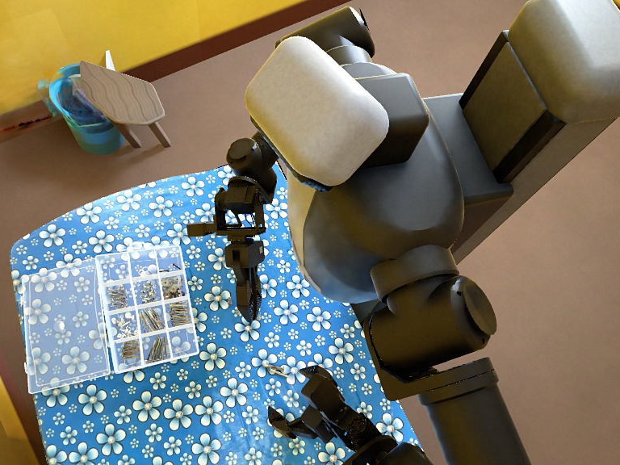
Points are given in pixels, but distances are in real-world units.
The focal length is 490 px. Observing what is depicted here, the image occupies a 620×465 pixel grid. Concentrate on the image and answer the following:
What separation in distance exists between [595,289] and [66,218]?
2083 mm

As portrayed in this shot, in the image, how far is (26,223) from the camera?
192.3 cm

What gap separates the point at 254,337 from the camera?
113.4 centimetres

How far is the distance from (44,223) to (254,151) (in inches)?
52.46

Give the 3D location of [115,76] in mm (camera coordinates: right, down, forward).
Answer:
(-756, -608, 1885)

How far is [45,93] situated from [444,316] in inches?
79.83

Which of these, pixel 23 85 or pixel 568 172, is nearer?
pixel 23 85

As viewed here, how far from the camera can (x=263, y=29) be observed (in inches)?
98.35

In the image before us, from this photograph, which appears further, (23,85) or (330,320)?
(23,85)

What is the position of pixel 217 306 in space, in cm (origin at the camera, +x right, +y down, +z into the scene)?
(-21.9, 17.5, 115.4)

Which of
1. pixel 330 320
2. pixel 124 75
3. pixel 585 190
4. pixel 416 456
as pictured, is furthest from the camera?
pixel 585 190

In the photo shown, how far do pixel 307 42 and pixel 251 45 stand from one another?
2134 mm

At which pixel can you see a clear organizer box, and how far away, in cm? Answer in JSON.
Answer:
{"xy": [60, 351], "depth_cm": 105.0}

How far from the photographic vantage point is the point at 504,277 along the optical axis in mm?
2119

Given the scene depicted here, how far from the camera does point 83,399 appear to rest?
1.025 meters

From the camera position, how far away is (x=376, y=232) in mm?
578

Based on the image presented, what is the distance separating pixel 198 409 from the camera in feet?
3.443

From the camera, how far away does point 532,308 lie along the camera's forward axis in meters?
2.072
